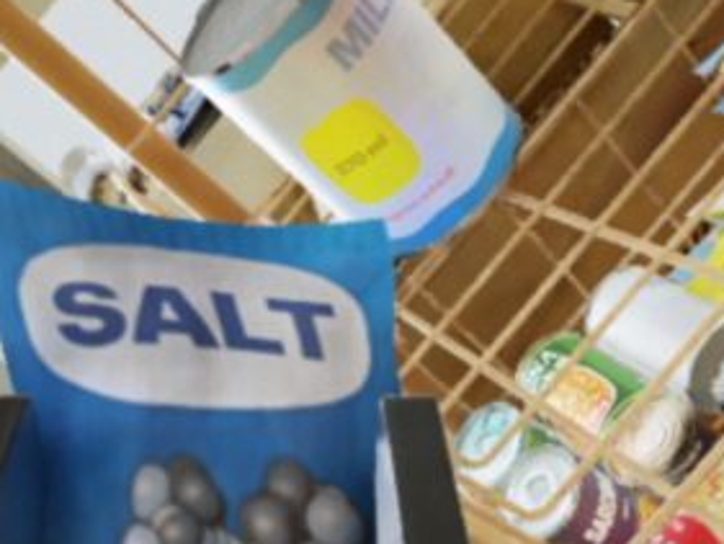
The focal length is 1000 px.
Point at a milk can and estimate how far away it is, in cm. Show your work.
Pixel: (367, 86)
Edges: (283, 166), (431, 18)
Span in pixels = √((431 - 283)² + (166 - 18)²) = 209 px
True span ≈ 6.9 cm
Distance from the camera = focal length · true span / span in pixels = 1000 · 6.9 / 209 = 33.0 cm
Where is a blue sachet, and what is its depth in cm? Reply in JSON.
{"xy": [184, 339], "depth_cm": 13.3}
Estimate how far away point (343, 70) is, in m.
0.314
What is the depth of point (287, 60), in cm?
30.9
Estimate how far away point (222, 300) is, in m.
0.139
